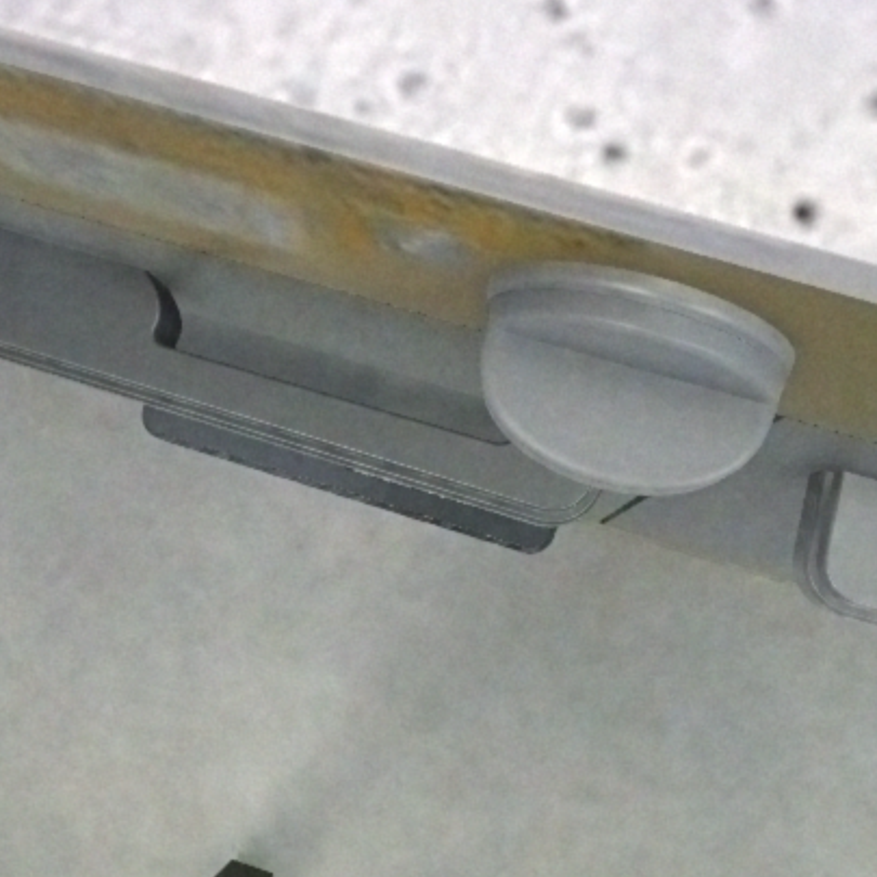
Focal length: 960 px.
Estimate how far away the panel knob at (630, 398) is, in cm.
16.1
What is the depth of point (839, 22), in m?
0.110
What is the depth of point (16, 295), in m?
0.252
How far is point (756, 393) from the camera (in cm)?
15.4
